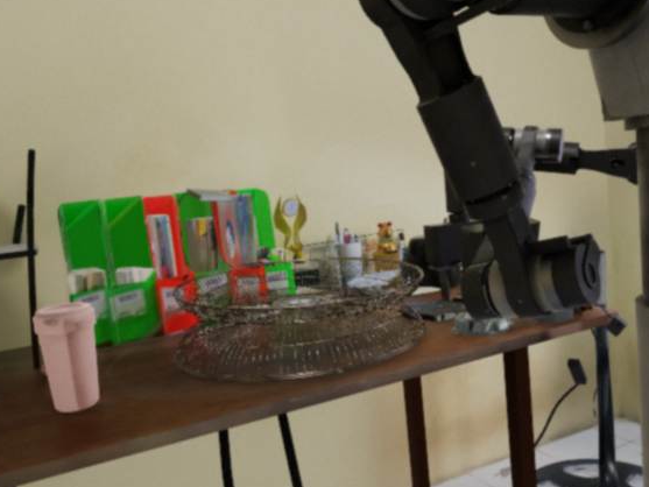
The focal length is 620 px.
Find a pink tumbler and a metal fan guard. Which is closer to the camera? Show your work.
Pink tumbler: pixel (79, 369), depth ≈ 95.2 cm
Metal fan guard: pixel (275, 302), depth ≈ 125.8 cm
Comparison: 95.2 < 125.8
Answer: pink tumbler
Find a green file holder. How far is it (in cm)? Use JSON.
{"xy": [133, 306], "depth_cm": 134.3}
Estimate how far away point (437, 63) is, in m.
0.71
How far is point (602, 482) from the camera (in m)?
1.81
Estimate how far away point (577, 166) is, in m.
1.15
